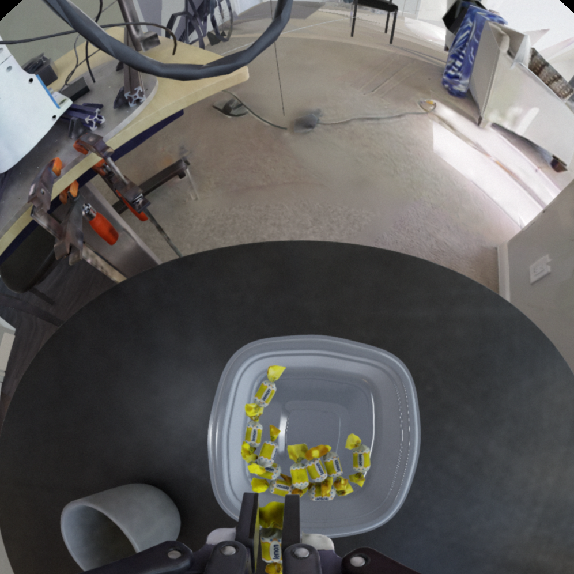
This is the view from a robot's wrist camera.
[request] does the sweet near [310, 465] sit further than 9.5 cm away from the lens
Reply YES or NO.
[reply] YES.
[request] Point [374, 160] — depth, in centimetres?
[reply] Approximately 135.3 cm.
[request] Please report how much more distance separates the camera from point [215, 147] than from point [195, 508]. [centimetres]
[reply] Approximately 122.8 cm.
